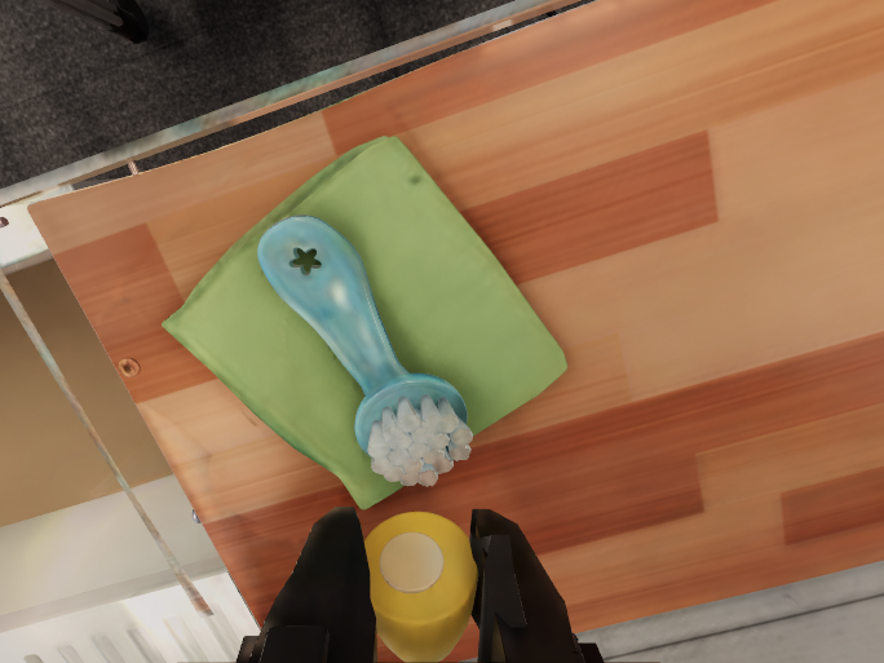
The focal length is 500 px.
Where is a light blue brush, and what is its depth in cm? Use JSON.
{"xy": [409, 427], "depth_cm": 15.7}
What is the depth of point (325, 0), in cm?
60.1
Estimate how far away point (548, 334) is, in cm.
17.6
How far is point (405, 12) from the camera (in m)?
0.606
